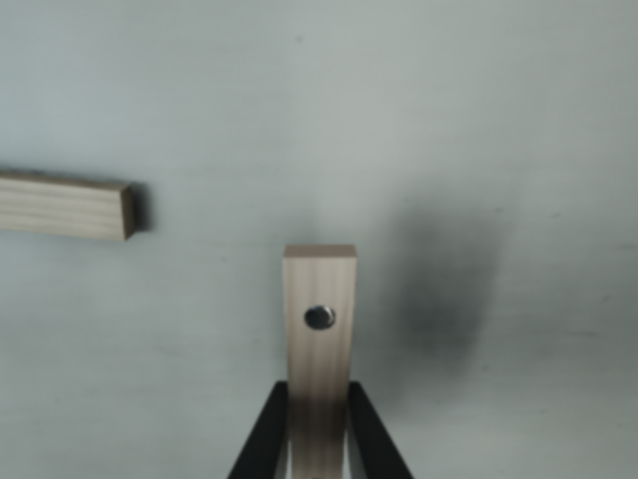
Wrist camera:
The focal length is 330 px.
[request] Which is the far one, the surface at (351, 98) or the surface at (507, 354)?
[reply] surface at (507, 354)
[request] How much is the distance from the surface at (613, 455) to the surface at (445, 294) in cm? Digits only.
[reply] 14.5
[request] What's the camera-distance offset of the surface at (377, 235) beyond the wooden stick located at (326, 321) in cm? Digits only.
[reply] 3.7
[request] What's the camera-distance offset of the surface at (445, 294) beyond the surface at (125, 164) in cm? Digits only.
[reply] 2.8
